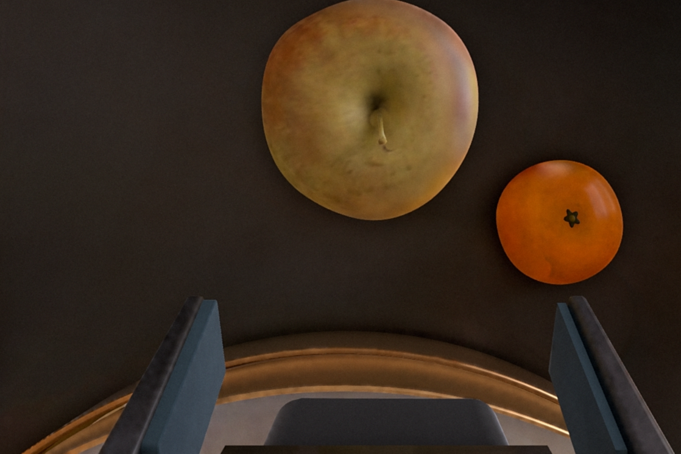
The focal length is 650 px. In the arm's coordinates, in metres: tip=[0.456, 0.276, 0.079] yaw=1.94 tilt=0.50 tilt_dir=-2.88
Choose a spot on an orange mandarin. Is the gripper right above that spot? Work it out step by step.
Orange mandarin: at (536, 219)
Going straight down, the gripper lands at: (370, 288)
Gap right in the image ≈ 0.058 m
Gap up in the image ≈ 0.028 m
Image right, in the arm's axes = (cos(yaw), sin(yaw)) = (cos(1.94), sin(1.94)) = (-0.361, 0.933)
Image up, in the arm's axes = (-sin(yaw), cos(yaw)) = (-0.933, -0.361)
Move = gap right × image right + gap up × image up = 0.058 × (-0.361, 0.933) + 0.028 × (-0.933, -0.361) = (-0.047, 0.044) m
New position = tip + move = (0.456, 0.276) + (-0.047, 0.044) = (0.409, 0.320) m
Distance to move = √((-0.047)² + 0.044²) = 0.064 m
Lined up (within 0.02 m)? 0.064 ≥ 0.02, so no
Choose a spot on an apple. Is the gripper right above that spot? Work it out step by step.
Apple: at (362, 77)
Going straight down, the gripper lands at: (370, 288)
Gap right in the image ≈ -0.005 m
Gap up in the image ≈ 0.073 m
Image right, in the arm's axes = (cos(yaw), sin(yaw)) = (cos(1.94), sin(1.94)) = (-0.361, 0.933)
Image up, in the arm's axes = (-sin(yaw), cos(yaw)) = (-0.933, -0.361)
Move = gap right × image right + gap up × image up = -0.005 × (-0.361, 0.933) + 0.073 × (-0.933, -0.361) = (-0.066, -0.031) m
New position = tip + move = (0.456, 0.276) + (-0.066, -0.031) = (0.390, 0.245) m
Distance to move = √((-0.066)² + (-0.031)²) = 0.073 m
Lined up (within 0.02 m)? 0.073 ≥ 0.02, so no
